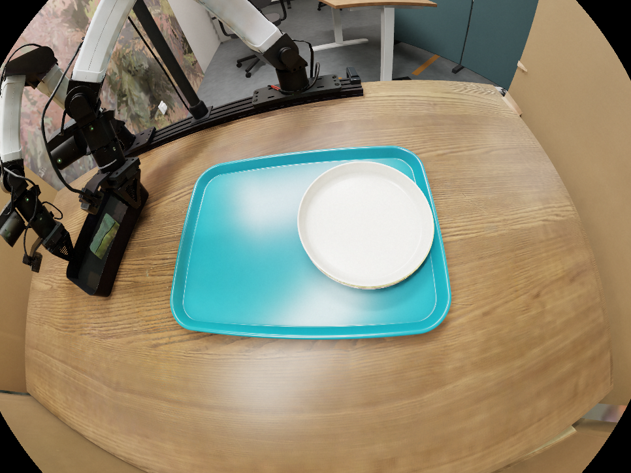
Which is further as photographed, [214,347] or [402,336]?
[214,347]

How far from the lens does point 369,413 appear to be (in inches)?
9.80

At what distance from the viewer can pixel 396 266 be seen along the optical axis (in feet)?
1.006

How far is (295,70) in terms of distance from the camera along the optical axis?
40.6 cm

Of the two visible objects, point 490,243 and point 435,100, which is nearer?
point 490,243

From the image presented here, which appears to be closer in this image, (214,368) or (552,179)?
(214,368)

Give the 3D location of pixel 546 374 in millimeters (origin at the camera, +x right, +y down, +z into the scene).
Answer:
(355, 208, 213)

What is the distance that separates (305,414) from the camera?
0.849ft

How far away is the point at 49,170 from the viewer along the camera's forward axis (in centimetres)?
57.5

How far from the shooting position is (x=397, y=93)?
18.82 inches

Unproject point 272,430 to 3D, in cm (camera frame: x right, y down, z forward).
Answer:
(-5.6, 25.8, 25.3)

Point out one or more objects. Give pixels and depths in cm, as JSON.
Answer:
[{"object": "white plate", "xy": [352, 220], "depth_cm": 33.7}, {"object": "green sponge", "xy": [109, 232], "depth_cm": 40.8}]

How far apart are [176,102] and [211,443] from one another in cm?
227.9

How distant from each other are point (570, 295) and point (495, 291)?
0.181 metres

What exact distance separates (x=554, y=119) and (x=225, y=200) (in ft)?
2.339

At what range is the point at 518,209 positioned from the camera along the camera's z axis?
1.074 ft

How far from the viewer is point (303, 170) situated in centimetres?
40.9

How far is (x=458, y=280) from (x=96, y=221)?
2.546ft
